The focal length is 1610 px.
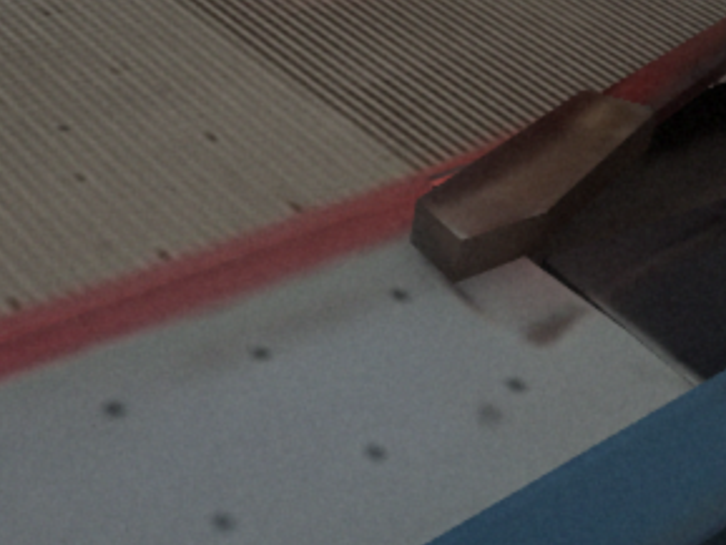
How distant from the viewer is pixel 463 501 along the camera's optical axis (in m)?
0.445

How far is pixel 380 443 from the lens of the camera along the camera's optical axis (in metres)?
0.460

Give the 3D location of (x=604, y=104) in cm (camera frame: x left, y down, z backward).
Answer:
(-8.9, -6.2, -59.0)

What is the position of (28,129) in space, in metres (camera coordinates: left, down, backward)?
(0.118, -0.051, -0.570)

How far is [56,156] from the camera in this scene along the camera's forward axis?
1.829 ft

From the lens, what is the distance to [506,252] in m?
0.531

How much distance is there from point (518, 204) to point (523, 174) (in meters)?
0.021

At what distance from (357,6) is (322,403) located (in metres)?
0.250

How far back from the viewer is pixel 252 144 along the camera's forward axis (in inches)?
22.69

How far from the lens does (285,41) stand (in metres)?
0.640

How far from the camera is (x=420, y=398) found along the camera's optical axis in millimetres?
477

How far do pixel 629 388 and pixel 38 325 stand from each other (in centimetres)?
17.9

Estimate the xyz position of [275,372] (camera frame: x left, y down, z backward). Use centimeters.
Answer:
(2.6, 3.0, -48.0)

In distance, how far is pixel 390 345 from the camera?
49.5 centimetres

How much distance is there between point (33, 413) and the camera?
45.6 cm

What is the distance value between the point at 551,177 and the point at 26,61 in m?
0.205
